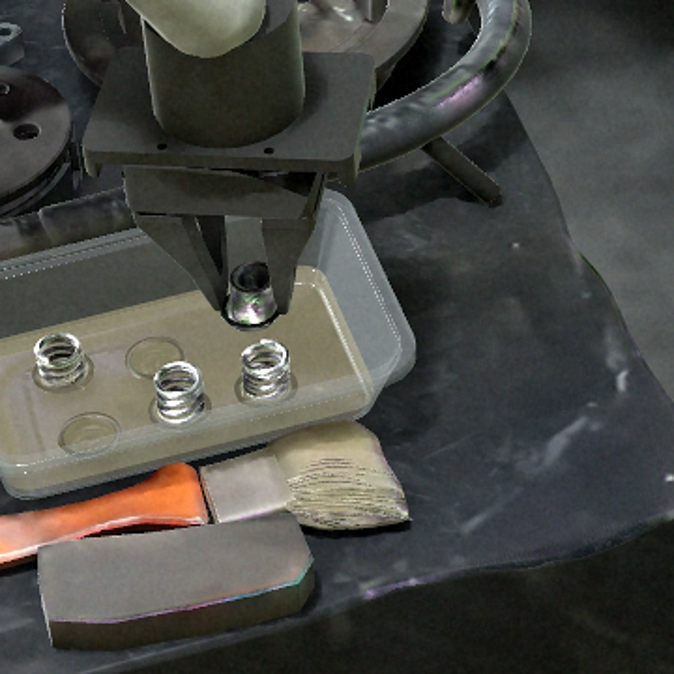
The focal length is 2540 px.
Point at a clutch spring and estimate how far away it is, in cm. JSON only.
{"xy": [42, 352], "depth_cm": 101.1}
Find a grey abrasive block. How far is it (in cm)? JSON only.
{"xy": [242, 562], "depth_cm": 91.6}
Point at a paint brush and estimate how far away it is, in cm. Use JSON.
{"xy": [337, 472], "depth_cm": 95.3}
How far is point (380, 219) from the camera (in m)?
1.08
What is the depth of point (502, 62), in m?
1.08
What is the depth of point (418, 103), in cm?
105.7
